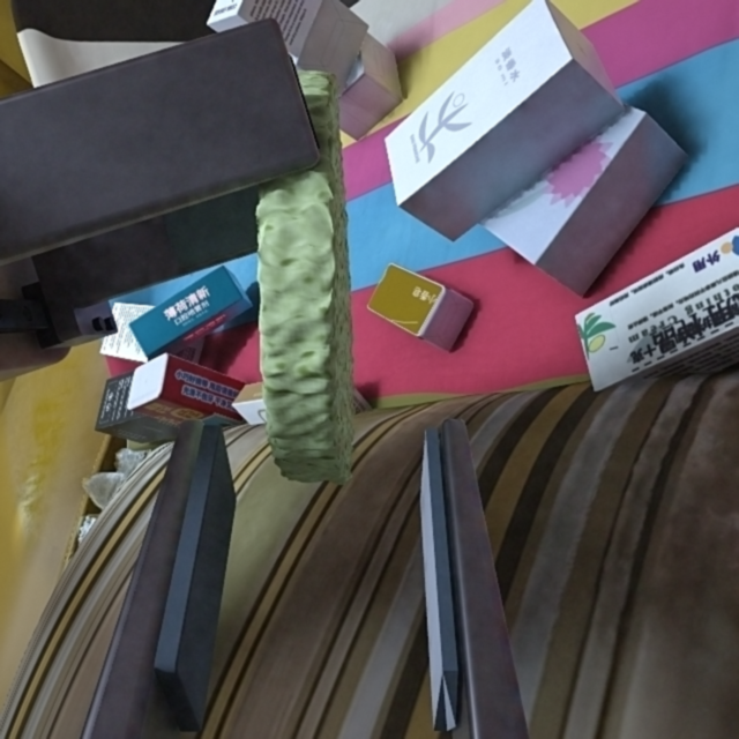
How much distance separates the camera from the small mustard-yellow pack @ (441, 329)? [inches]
14 inches, roughly.
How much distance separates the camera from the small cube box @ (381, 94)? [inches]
17 inches, roughly.
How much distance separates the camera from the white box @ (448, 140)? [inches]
12 inches, roughly.
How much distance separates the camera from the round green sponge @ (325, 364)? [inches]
5 inches, roughly.
